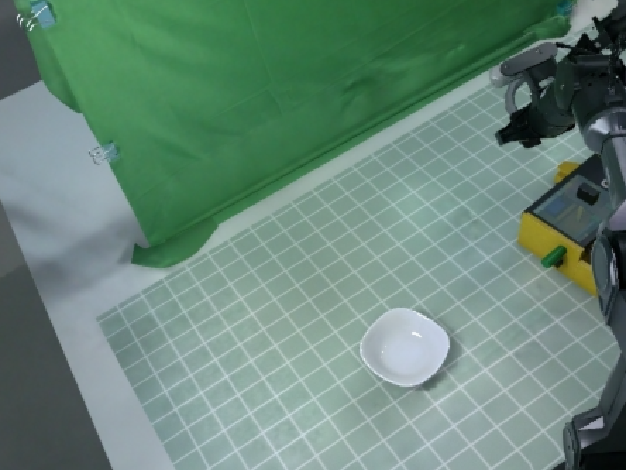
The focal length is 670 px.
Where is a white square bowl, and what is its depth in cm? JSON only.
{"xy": [398, 356], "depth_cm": 106.0}
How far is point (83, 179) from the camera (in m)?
1.439
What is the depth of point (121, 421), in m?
1.085
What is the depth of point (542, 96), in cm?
85.4
